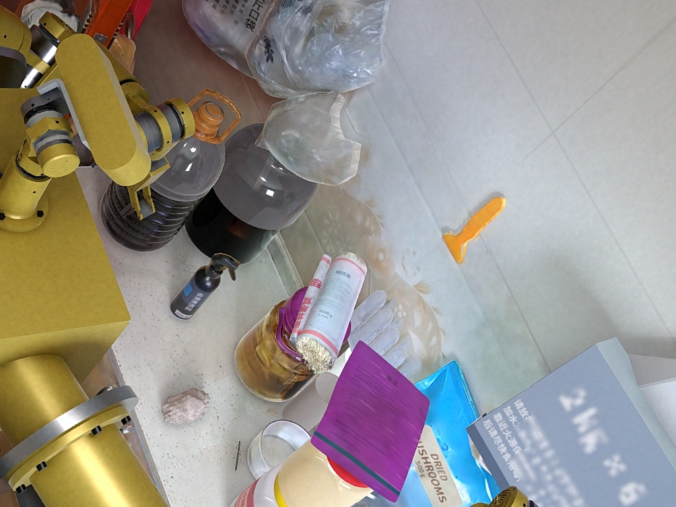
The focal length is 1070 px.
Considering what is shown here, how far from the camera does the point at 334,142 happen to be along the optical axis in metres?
1.919

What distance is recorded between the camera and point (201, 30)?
84.57 inches

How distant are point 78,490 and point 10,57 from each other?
0.517 m

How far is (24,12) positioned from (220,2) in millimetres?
364

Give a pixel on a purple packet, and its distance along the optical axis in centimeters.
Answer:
(380,445), 165.1 centimeters

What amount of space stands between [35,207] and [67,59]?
170 millimetres

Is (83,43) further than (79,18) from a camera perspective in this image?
No

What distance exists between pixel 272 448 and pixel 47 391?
3.176 feet

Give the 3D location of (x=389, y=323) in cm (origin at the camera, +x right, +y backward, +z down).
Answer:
(9.5, -196.8, 12.9)

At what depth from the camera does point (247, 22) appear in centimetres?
204.6

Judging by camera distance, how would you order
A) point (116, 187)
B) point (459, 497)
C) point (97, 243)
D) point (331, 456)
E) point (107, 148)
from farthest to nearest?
point (116, 187) → point (459, 497) → point (331, 456) → point (97, 243) → point (107, 148)

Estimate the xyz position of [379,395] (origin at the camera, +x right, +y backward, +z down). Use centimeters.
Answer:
(6.6, -171.0, 22.6)

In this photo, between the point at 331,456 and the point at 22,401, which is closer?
the point at 22,401

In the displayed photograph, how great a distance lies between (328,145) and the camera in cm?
190.3

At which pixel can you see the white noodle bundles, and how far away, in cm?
(335, 298), 192.7 cm

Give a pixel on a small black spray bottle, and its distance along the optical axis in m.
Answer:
(193, 292), 1.993 m

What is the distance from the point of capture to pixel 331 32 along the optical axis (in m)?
1.907

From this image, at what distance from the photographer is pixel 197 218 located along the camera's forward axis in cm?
213.9

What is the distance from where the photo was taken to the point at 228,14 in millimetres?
2064

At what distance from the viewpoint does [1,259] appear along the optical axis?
1.076 m
